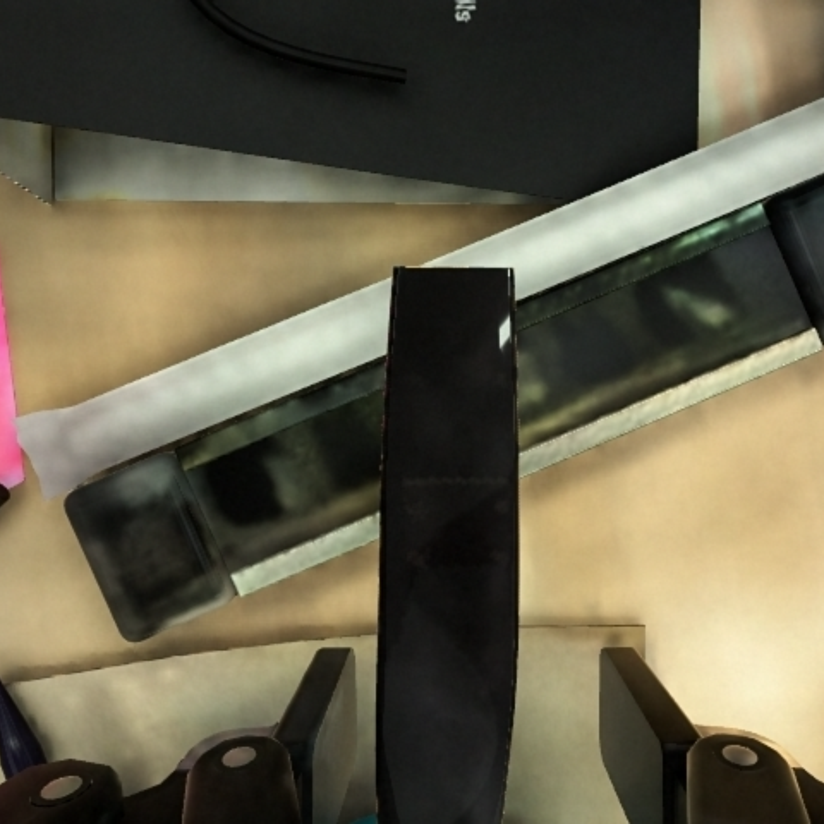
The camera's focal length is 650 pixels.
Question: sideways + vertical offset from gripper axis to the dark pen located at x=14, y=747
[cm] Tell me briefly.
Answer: Roughly 11.2 centimetres to the left and 2.8 centimetres down.

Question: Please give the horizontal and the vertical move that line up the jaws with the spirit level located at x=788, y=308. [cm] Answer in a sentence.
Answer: Slide 7.8 centimetres to the right and 7.9 centimetres up.

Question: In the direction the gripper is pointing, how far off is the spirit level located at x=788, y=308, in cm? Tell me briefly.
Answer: Roughly 3.4 centimetres.

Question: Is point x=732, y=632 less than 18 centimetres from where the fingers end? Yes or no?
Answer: Yes

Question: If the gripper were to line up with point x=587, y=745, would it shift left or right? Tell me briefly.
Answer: Should be right.

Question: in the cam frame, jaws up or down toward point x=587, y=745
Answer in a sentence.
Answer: It's down.

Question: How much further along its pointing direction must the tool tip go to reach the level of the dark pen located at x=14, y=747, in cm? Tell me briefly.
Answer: Approximately 3.2 centimetres.

